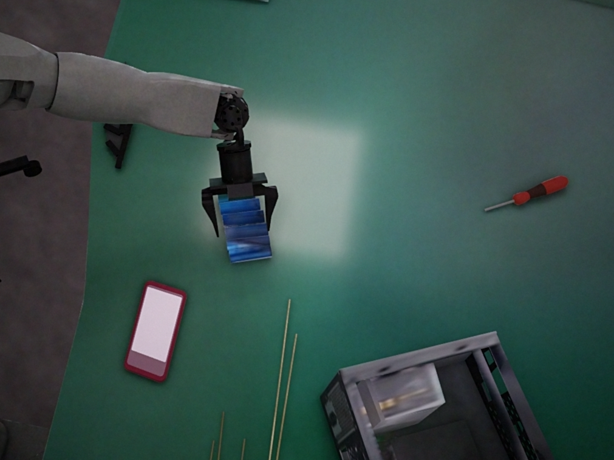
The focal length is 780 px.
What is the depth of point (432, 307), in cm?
147.5
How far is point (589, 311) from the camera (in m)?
1.465
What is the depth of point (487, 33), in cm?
174.9
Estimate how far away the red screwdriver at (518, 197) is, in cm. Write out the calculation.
Real span ≈ 17.6 cm
Endpoints: (484, 210), (567, 179)
Span in the image = sqrt((567 - 484)^2 + (210 - 179)^2) = 89 px
Depth = focal length * real span / span in the image = 780 * 17.6 / 89 = 154.2 cm
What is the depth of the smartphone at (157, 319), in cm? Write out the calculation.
Real span ≈ 17.7 cm
Endpoints: (143, 376), (167, 285)
Span in the image = sqrt((167 - 143)^2 + (376 - 285)^2) = 94 px
Depth = focal length * real span / span in the image = 780 * 17.7 / 94 = 146.9 cm
